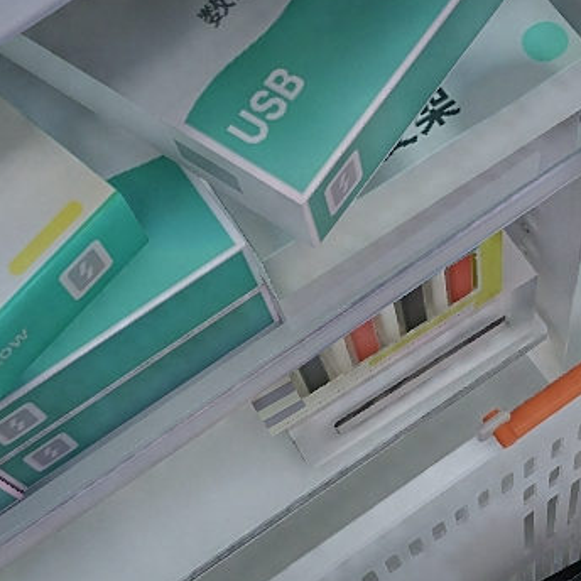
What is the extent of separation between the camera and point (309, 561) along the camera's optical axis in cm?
57.9

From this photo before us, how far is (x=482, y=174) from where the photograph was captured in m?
0.403

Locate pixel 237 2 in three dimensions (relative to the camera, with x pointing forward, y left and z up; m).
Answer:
(0.361, 0.015, 0.079)

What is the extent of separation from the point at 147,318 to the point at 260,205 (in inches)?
1.81

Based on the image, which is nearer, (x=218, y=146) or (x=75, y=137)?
(x=218, y=146)

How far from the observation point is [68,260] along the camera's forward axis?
1.128 feet

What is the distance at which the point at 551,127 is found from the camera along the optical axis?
0.399 m

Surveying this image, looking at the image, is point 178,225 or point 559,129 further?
point 559,129

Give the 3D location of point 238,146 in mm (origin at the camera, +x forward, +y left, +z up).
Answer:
(344, 14, 38)

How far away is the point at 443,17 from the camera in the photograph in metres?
0.349

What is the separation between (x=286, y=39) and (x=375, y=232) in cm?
6.7

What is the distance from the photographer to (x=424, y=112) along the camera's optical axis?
0.373m

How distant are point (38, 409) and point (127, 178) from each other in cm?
7.2

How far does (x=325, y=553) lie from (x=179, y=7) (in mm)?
296

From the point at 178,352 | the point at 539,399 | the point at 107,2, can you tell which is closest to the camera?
the point at 107,2

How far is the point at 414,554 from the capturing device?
61.8 centimetres

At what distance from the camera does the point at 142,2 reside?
0.365 metres
